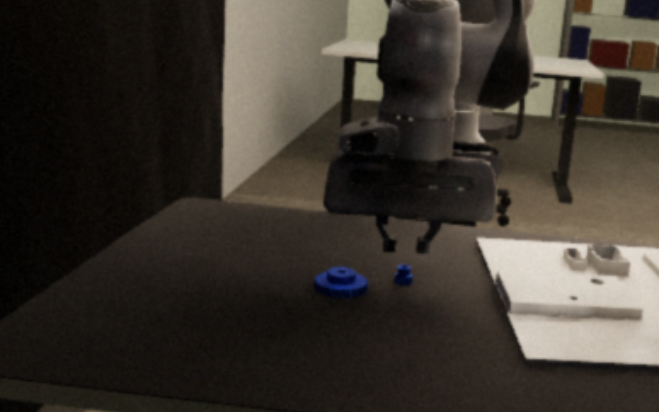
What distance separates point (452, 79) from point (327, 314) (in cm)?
29.0

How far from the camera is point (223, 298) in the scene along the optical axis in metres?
0.931

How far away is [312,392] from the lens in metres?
0.734

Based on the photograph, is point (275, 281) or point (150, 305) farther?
point (275, 281)

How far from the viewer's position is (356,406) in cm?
71.3

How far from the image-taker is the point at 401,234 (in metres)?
1.190

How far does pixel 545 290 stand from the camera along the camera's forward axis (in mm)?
940

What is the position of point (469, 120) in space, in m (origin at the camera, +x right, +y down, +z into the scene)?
(0.238, -0.146, 1.405)

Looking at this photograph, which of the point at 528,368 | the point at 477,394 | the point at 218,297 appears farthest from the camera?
the point at 218,297

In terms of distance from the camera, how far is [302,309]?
2.993 feet

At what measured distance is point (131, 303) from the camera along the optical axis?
0.907m

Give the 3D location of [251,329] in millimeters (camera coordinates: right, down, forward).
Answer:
(-79, 126, 856)

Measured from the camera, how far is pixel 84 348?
2.629 ft

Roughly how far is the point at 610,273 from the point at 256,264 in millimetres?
449

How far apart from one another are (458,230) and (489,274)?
0.191 metres

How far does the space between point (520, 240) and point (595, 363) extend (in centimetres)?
38.0

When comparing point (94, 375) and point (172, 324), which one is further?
point (172, 324)
